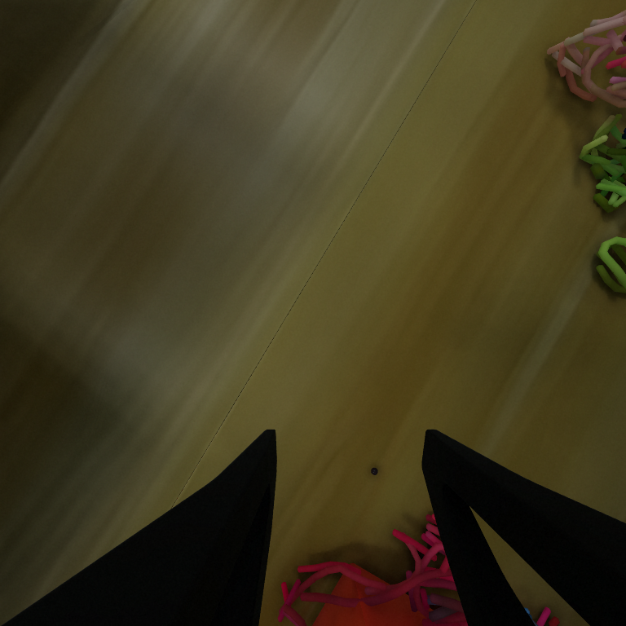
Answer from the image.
### How far off is pixel 243,601 from whoever took this picture?
1: 34 mm
2: 9 mm
3: 17 mm
4: 67 mm
4

### Is pixel 257,548 more than 30 mm from where the picture was taken?
1: No
2: Yes
2

### Find the distance between pixel 267,535 and the camera.
1: 169 mm
2: 80 mm
3: 37 mm
2

